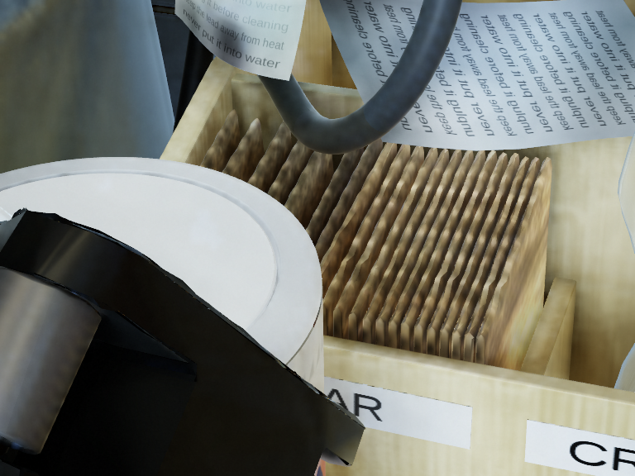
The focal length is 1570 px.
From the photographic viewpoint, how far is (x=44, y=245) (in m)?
0.131

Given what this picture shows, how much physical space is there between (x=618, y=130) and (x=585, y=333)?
0.069 metres

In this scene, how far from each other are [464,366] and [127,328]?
216 millimetres

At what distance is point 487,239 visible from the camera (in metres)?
0.368

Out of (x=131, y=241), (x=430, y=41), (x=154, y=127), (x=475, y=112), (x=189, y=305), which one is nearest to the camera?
(x=189, y=305)

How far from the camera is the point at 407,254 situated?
1.202ft

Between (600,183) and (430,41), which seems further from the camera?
(600,183)

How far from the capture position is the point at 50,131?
1.422 ft

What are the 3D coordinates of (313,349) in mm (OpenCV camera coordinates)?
(-1, 18, 251)

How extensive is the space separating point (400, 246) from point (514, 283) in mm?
28

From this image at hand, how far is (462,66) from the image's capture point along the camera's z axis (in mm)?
375

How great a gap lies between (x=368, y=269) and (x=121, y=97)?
13.3 cm

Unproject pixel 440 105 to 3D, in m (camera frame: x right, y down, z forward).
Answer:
(0.029, -0.031, 0.368)

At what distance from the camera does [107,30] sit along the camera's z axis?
1.488 feet

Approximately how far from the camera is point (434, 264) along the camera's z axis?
0.363m

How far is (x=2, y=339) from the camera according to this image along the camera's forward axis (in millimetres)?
128
